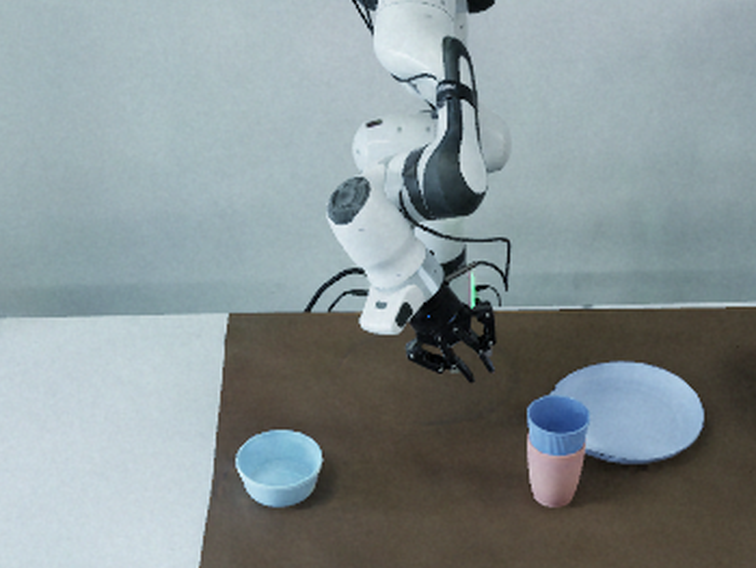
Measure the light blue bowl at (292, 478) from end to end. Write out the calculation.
Actual size ≈ 11.5 cm
Edges: (237, 468), (319, 468)
Size in the image = 319 − 237 = 82 px
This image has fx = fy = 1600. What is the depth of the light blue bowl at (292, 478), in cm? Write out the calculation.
Distance from the camera = focal length × actual size / size in the image = 1600 × 11.5 / 82 = 224.4 cm
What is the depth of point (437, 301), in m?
2.124
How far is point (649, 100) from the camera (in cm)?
305.5
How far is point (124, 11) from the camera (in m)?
2.990
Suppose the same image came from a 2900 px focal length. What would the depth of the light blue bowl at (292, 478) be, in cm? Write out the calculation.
Distance from the camera = focal length × actual size / size in the image = 2900 × 11.5 / 82 = 406.7 cm
